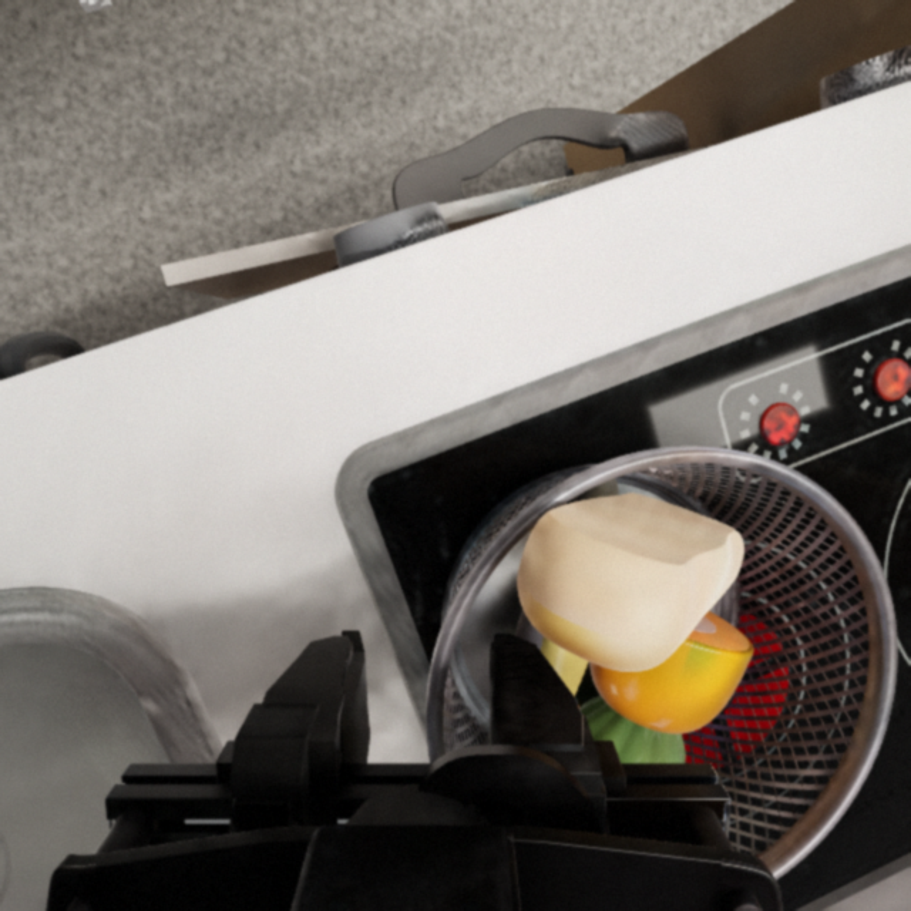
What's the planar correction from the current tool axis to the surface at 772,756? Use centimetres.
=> 8.6 cm to the right / 3.0 cm down
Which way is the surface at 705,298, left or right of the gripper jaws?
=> Right
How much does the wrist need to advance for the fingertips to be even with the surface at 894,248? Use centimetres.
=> 6.7 cm
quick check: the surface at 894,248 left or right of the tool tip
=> Right
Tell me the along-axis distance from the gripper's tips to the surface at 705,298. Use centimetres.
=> 5.5 cm
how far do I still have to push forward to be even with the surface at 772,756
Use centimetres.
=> 2.1 cm
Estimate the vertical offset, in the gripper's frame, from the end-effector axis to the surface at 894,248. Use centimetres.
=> 9.9 cm up
